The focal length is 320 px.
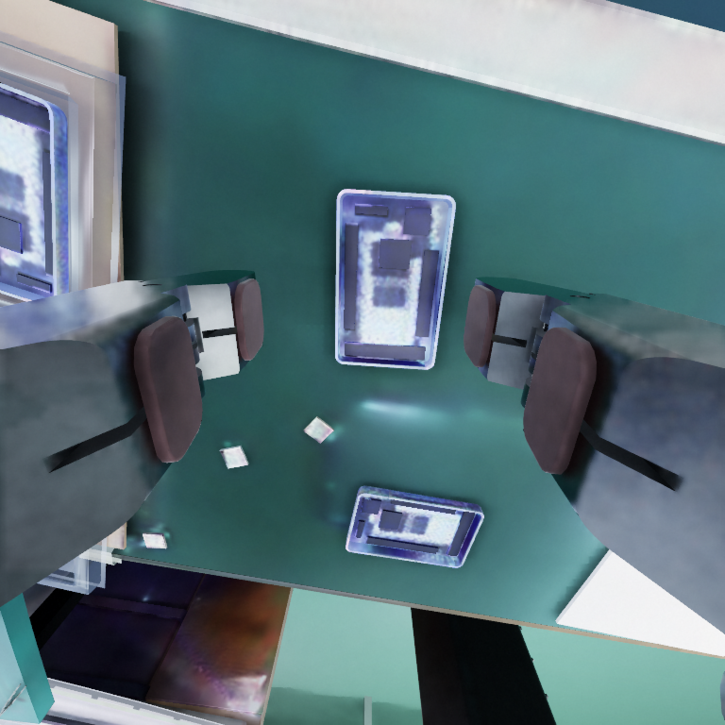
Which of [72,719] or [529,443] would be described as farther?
[72,719]

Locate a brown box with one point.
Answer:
(208,647)

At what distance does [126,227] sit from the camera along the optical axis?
0.619 ft

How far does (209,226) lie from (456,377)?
181mm

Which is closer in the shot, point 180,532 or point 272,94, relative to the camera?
point 272,94

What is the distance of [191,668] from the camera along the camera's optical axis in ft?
2.33

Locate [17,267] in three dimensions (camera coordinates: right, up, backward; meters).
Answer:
(-0.193, 0.053, -0.179)

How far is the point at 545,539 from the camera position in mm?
269

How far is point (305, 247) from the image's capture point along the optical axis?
0.623 ft

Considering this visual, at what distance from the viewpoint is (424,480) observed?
25.0cm

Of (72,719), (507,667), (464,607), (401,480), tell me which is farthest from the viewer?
(72,719)

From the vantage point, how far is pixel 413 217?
18.0 cm

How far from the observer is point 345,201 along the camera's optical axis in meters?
0.18

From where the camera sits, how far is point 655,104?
0.16 meters

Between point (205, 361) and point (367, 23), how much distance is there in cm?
17.3

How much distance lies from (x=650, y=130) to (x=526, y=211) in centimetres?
6.8

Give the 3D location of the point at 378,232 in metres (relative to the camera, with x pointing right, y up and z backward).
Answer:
(0.009, 0.075, -0.184)

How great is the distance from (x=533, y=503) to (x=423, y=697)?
48.4cm

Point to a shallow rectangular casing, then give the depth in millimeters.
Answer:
(426, 527), 265 millimeters

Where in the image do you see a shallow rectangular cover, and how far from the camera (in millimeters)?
[399,275], 192 millimeters
